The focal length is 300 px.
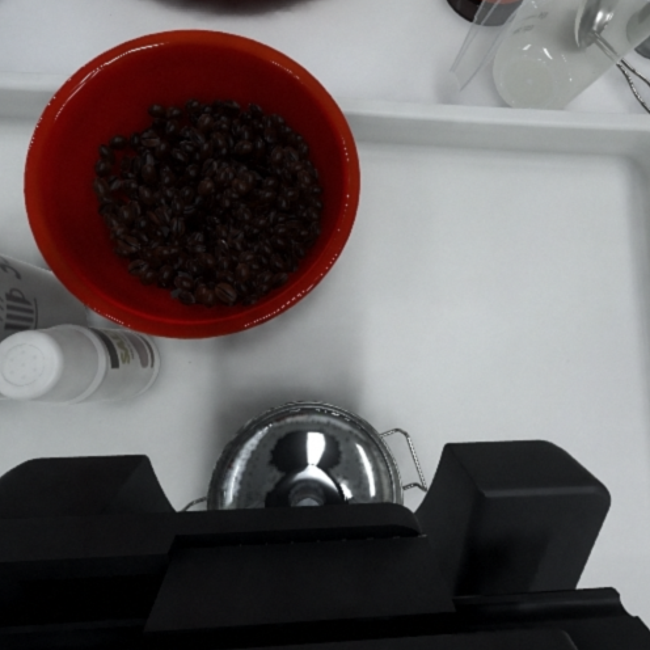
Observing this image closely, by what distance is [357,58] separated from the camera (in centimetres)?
23.1

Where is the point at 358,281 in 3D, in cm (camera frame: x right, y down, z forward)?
(2.3, -3.0, 20.6)

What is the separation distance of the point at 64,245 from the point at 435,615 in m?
0.19

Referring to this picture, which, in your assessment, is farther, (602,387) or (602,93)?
(602,93)

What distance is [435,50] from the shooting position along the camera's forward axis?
0.775 feet

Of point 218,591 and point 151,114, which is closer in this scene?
point 218,591

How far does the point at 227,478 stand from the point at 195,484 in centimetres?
5.1

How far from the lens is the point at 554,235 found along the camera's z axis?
0.719 ft

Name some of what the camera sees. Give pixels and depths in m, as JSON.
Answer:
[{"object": "white salt shaker", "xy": [29, 364], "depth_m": 0.122}, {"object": "small steel pot", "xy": [384, 444], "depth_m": 0.157}]

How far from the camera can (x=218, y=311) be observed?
0.17m

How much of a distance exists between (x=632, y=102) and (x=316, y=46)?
25.1 cm

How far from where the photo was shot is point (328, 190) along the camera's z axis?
0.573 ft

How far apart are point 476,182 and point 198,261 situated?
200 mm

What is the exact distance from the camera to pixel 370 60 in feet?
0.76

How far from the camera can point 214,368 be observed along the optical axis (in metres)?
0.19

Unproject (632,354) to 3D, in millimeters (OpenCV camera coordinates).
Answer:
(213, 20, 211)

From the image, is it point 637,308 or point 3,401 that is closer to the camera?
point 3,401

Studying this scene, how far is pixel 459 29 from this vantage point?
0.787ft
